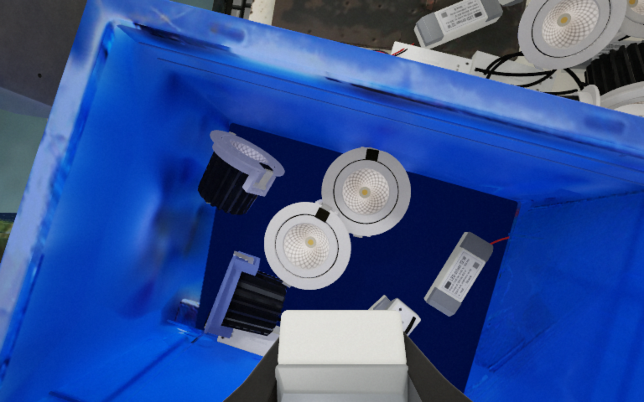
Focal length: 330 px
the white driver box seen at x=459, y=23 depth from viewpoint (inches):
15
the led light seen at x=353, y=180 camera depth (inches):
13
point x=37, y=393 camera depth (inches):
9
point x=136, y=160 camera depth (inches):
10
camera-to-point x=494, y=219 distance (inches):
15
point x=641, y=43 depth value (inches):
13
point x=427, y=151 z-depth (inches):
11
camera-to-point x=272, y=401 distance (inches):
3
